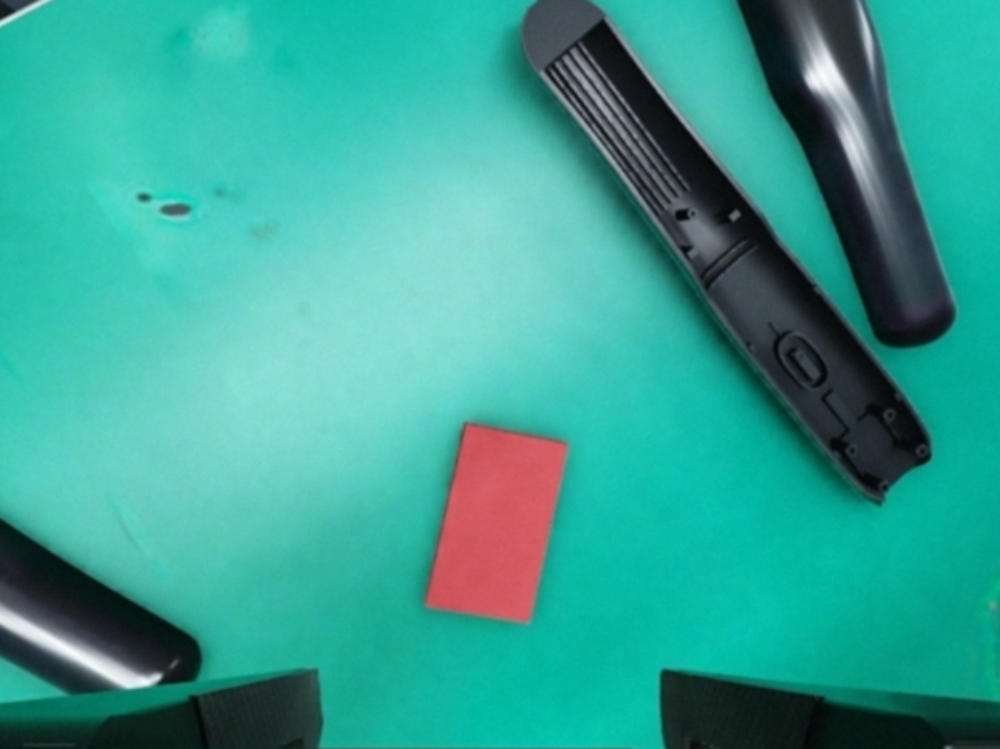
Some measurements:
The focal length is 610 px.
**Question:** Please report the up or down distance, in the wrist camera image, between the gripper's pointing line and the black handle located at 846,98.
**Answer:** Up 0.166 m

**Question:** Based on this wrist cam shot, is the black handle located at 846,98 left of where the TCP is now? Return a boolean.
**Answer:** False

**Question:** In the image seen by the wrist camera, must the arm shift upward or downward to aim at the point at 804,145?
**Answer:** Up

